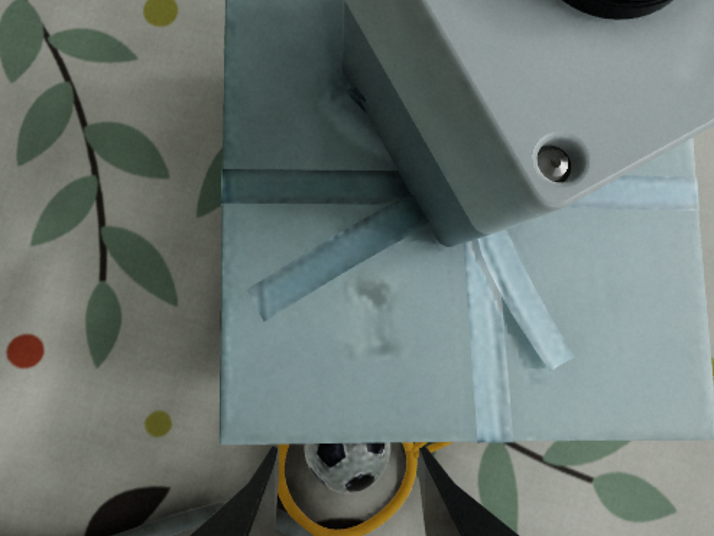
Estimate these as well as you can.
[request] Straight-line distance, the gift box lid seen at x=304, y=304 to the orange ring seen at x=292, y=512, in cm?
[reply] 10.9 centimeters
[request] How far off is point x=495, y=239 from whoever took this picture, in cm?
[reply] 15.6 centimeters
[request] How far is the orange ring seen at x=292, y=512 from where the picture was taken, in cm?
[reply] 21.3 centimeters
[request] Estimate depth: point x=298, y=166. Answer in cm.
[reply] 15.5 centimeters
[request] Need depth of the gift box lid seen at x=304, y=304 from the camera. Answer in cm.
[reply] 15.2 centimeters
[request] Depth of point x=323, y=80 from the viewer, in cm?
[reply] 15.7 centimeters
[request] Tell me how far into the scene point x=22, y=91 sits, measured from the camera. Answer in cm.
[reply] 21.8 centimeters
